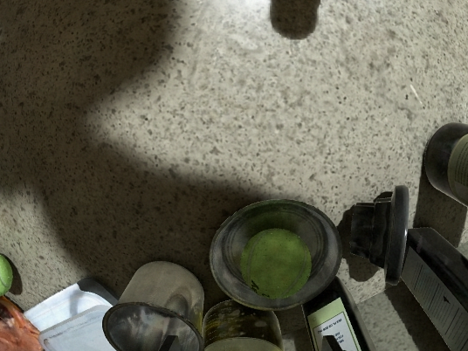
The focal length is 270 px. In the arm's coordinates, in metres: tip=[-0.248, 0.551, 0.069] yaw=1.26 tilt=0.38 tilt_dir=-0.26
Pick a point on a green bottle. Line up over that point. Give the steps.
Green bottle: pixel (454, 280)
Spot straight below the gripper: (248, 273)
Gap right in the picture ≈ 0.181 m
Gap up in the picture ≈ 0.009 m (measured in the arm's xy plane; from this camera angle, the point appears below the landing spot)
Picture right, in the arm's axes = (cos(yaw), sin(yaw)) = (cos(1.26), sin(1.26)) = (0.306, 0.952)
Picture up, in the arm's axes = (-sin(yaw), cos(yaw)) = (-0.952, 0.306)
Move = gap right · picture right + gap up · picture up = 0.181 · (0.306, 0.952) + 0.009 · (-0.952, 0.306) = (0.047, 0.175) m
Goal = tip + move = (-0.248, 0.551) + (0.047, 0.175) = (-0.201, 0.726) m
Distance to move = √(0.047² + 0.175²) = 0.181 m
Lined up before the move (within 0.02 m)? 0.181 ≥ 0.02, so no
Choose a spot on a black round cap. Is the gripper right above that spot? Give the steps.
Black round cap: pixel (381, 237)
Spot straight below the gripper: (248, 273)
Gap right in the picture ≈ 0.115 m
Gap up in the picture ≈ 0.034 m
Picture right, in the arm's axes = (cos(yaw), sin(yaw)) = (cos(1.26), sin(1.26)) = (0.306, 0.952)
Picture up, in the arm's axes = (-sin(yaw), cos(yaw)) = (-0.952, 0.306)
Move = gap right · picture right + gap up · picture up = 0.115 · (0.306, 0.952) + 0.034 · (-0.952, 0.306) = (0.003, 0.120) m
Goal = tip + move = (-0.248, 0.551) + (0.003, 0.120) = (-0.245, 0.671) m
Distance to move = √(0.003² + 0.120²) = 0.120 m
Lined up (within 0.02 m)? 0.120 ≥ 0.02, so no
